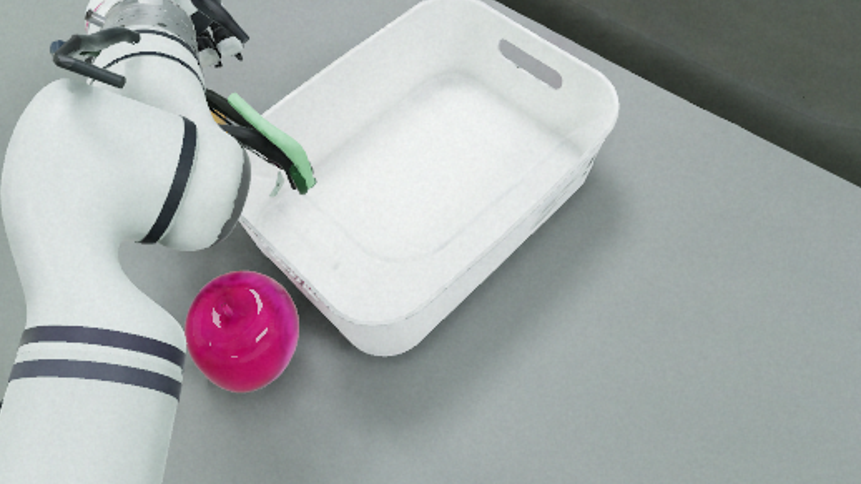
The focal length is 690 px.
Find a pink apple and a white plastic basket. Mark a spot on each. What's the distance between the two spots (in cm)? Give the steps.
Pink apple: at (260, 340), depth ≈ 46.0 cm
White plastic basket: at (429, 108), depth ≈ 64.9 cm
Difference in the image plane ≈ 21.1 cm
Depth difference = 64.9 - 46.0 = 18.9 cm
Straight-line distance = √(difference in the image plane² + depth difference²) = √(21.1² + 18.9²) = 28.3 cm
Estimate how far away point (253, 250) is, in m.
0.57
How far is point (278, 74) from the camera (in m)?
0.69
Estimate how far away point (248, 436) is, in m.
0.49
